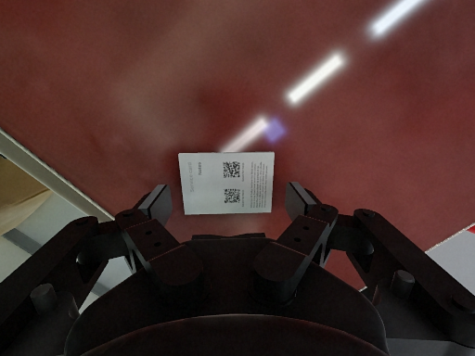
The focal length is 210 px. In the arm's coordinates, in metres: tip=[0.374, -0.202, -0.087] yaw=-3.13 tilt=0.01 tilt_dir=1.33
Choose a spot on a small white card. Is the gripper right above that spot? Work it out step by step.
Small white card: pixel (210, 185)
Going straight down, the gripper lands at: (228, 188)
Offset right in the picture ≈ -0.015 m
Offset up in the picture ≈ 0.002 m
Picture right, in the arm's axes = (cos(yaw), sin(yaw)) = (cos(-3.13), sin(-3.13)) = (-1.000, -0.012)
Picture up, in the arm's axes = (-sin(yaw), cos(yaw)) = (0.012, -1.000)
Move = offset right × picture right + offset up × picture up = -0.015 × (-1.000, -0.012) + 0.002 × (0.012, -1.000) = (0.015, -0.002) m
New position = tip + move = (0.374, -0.202) + (0.015, -0.002) = (0.389, -0.204) m
Length of the move = √(0.015² + (-0.002)²) = 0.015 m
Lined up (within 0.02 m)? 0.015 < 0.02, so yes
